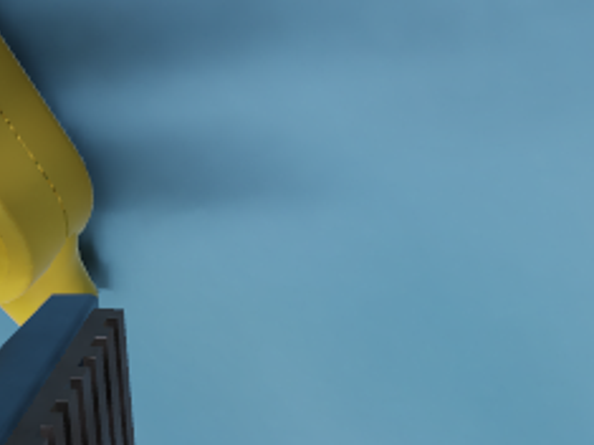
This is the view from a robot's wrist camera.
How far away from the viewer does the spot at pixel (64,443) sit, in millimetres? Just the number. 107
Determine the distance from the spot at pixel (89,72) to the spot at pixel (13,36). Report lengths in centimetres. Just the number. 2.1
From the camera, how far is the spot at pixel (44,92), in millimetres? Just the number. 315
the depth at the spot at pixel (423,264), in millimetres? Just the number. 297
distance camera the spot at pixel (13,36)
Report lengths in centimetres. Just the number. 30.6
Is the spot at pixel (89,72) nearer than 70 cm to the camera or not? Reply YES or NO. YES
